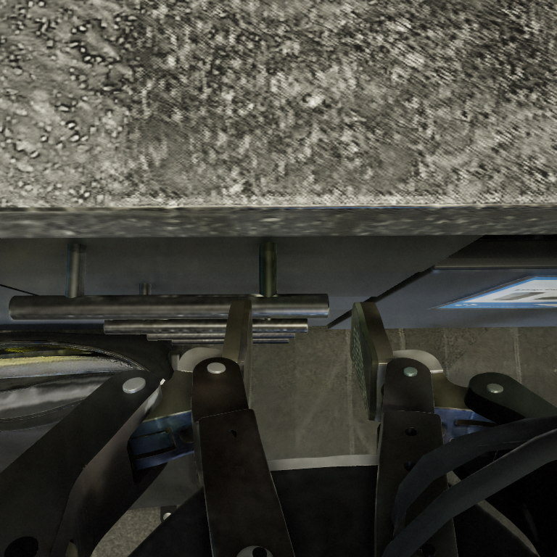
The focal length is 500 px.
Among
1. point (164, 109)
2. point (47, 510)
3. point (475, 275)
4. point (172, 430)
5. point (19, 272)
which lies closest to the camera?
point (47, 510)

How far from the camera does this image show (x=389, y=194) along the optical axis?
5.88 inches

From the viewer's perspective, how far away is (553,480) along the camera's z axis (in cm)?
10.4

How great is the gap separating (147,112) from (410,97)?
0.080 meters

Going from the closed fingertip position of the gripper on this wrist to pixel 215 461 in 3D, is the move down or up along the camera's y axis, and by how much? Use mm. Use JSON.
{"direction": "down", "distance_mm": 19}

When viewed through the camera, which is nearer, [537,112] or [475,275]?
[537,112]

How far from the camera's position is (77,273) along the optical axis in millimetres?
244

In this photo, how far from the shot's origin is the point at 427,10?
15.9 cm

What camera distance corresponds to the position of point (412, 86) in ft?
0.509

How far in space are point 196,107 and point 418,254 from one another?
0.165 metres

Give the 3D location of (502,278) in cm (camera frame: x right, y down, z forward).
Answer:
(16.5, 0.0, 37.0)

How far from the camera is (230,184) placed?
149 mm

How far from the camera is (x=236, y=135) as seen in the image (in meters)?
0.152

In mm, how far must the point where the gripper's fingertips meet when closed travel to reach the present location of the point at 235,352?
41

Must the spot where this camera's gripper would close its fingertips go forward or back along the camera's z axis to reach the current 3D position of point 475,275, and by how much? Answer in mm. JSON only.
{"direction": "forward", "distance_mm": 182}

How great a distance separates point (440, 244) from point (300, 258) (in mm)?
77

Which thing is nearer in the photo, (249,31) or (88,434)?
(88,434)

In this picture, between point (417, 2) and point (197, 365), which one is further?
point (417, 2)

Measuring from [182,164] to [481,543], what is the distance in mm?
120

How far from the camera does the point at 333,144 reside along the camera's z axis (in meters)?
0.152

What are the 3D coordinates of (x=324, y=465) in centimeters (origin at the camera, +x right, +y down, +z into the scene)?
(0.9, 3.7, 10.0)

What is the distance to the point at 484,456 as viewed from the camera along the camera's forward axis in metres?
0.127

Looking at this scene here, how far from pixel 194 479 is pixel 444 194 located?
90.1cm

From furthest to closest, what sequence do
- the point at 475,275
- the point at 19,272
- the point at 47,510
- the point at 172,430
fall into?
1. the point at 475,275
2. the point at 19,272
3. the point at 172,430
4. the point at 47,510

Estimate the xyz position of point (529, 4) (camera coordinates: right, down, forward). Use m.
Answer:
(0.080, -0.087, 0.160)

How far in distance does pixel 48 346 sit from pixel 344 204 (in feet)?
2.312

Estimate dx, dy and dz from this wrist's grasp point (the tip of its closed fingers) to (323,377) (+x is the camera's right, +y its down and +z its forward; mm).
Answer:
(80, 177, 808)
